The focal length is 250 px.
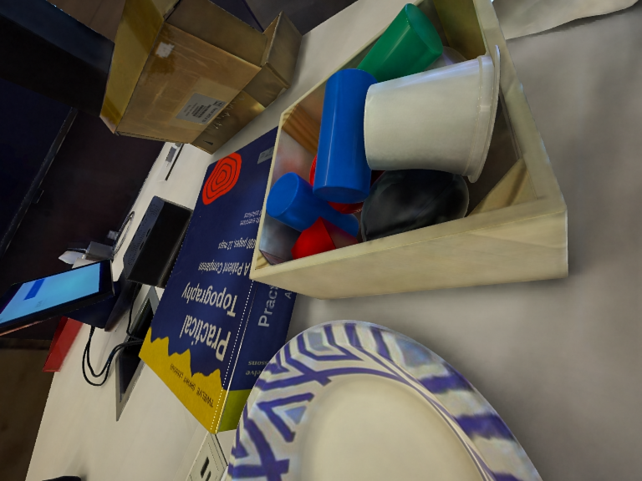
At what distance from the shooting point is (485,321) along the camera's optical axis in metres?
0.112

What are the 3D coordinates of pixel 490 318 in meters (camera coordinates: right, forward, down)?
(0.076, 0.111, 0.035)

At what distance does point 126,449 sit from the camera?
1.029ft

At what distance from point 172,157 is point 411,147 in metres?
0.951

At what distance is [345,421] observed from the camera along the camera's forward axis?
138mm

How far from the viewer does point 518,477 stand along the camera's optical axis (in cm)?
6.7

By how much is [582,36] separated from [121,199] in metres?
1.486

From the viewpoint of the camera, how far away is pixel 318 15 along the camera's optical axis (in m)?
0.617

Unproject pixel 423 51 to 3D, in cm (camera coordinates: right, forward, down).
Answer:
(4.8, 11.7, -8.9)

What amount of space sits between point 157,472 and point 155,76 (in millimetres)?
445

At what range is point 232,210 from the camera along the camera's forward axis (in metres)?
0.238

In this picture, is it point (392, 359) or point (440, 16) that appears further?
point (440, 16)

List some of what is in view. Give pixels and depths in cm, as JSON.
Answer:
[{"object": "tablet screen", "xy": [39, 296], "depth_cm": 49.1}, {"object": "white cup-shaped container", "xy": [436, 115], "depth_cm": 9.1}, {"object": "blue cylinder", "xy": [291, 210], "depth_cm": 13.9}, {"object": "cardboard box", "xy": [211, 68], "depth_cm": 31.7}]

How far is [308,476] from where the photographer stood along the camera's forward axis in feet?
0.460

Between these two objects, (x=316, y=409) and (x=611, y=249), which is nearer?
(x=611, y=249)

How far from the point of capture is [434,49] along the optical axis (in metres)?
0.119

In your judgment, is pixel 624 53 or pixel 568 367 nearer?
pixel 568 367

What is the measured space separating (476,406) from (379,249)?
0.188 feet
